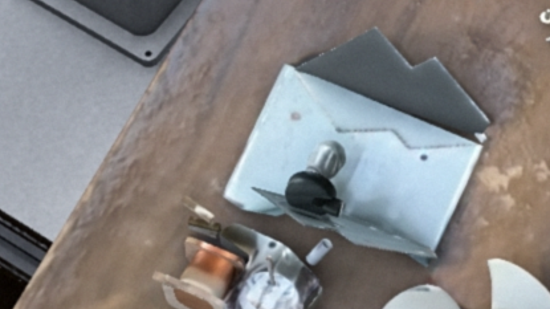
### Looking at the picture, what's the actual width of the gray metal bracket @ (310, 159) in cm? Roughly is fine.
~13 cm

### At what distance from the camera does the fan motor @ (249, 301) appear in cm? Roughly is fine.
~88 cm

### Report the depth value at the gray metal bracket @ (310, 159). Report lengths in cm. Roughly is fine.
~93 cm

